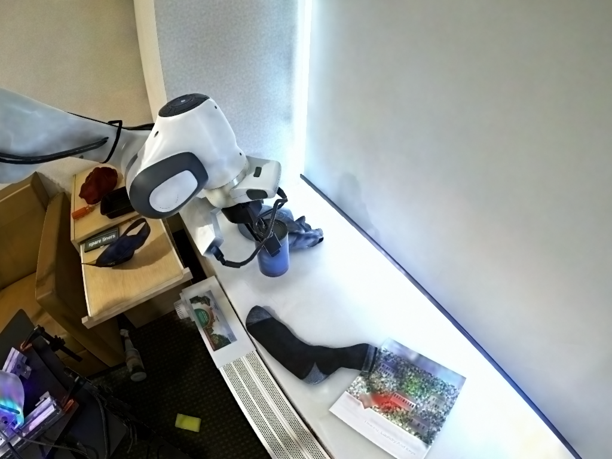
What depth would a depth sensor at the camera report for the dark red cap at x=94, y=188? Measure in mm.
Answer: ~960 mm
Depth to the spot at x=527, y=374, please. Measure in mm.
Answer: ~436 mm
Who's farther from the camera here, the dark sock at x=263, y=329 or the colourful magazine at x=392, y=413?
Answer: the dark sock
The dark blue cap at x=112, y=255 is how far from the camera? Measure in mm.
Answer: ~691 mm
